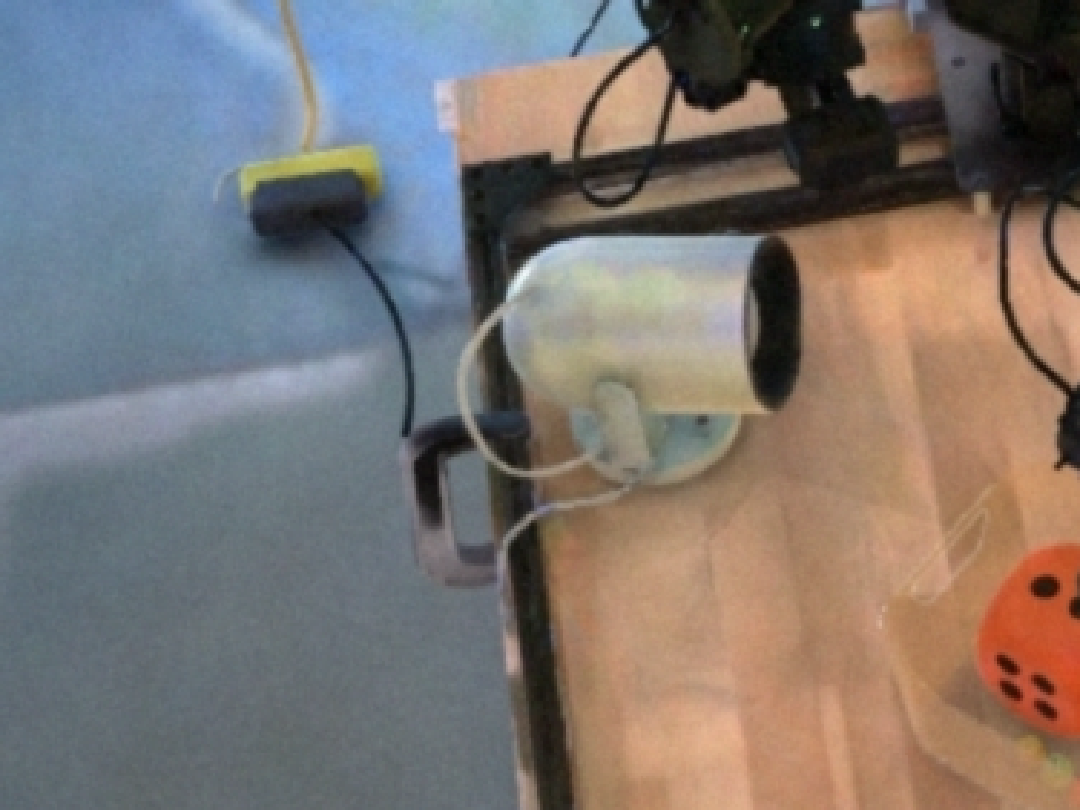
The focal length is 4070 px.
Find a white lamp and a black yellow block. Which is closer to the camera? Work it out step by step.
White lamp: at (659, 354), depth ~ 240.7 cm
Black yellow block: at (285, 202), depth ~ 380.2 cm
Depths: 240.7 < 380.2
Closer: white lamp
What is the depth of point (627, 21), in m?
3.97
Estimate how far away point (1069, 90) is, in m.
2.58
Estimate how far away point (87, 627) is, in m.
3.56
